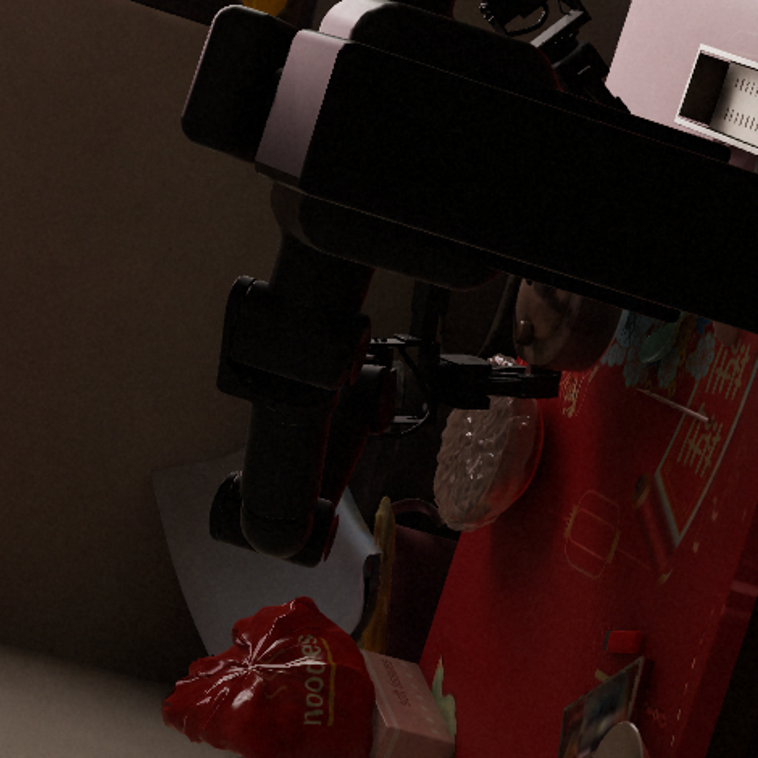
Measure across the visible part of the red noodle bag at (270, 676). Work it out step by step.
Actual size ≈ 22.4 cm
Edges: (187, 676), (369, 676)
Size in pixels = 369 - 187 = 182 px
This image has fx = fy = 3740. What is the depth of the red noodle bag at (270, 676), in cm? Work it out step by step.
Distance = focal length · actual size / size in pixels = 3740 · 22.4 / 182 = 460.3 cm
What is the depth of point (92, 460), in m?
5.32
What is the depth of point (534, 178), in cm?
353.7
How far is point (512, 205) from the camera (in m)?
3.53
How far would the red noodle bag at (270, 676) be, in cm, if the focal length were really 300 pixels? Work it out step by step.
Distance = focal length · actual size / size in pixels = 300 · 22.4 / 182 = 36.9 cm
